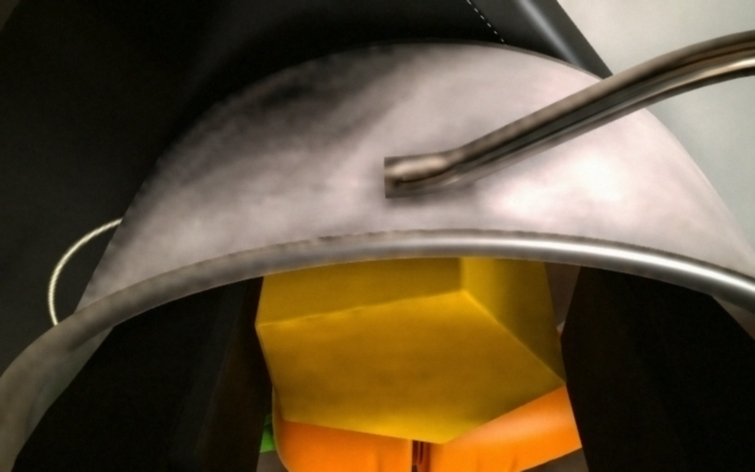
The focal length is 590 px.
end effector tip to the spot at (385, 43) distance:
1.5 in
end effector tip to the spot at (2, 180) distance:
3.2 in
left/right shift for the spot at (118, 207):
left by 2.2 in
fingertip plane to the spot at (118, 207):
1.2 in
